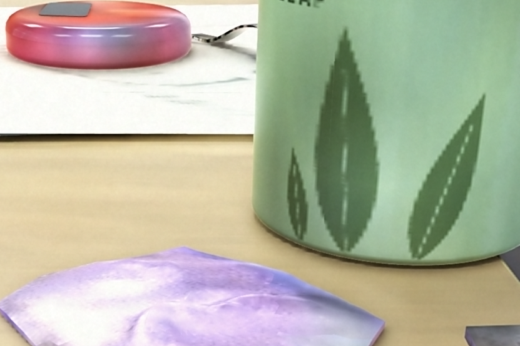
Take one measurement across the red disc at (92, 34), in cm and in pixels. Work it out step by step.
Actual size ≈ 8.9 cm
Endpoints: (5, 34), (191, 34)
Apparent size = 191 - 5 = 186 px
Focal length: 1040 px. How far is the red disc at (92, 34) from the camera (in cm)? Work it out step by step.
Distance = focal length × actual size / apparent size = 1040 × 8.9 / 186 = 49.8 cm
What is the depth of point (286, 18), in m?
0.28
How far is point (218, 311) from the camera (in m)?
0.25
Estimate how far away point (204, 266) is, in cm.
27.2
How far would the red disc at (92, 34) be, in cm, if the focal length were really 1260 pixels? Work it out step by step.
Distance = focal length × actual size / apparent size = 1260 × 8.9 / 186 = 60.3 cm
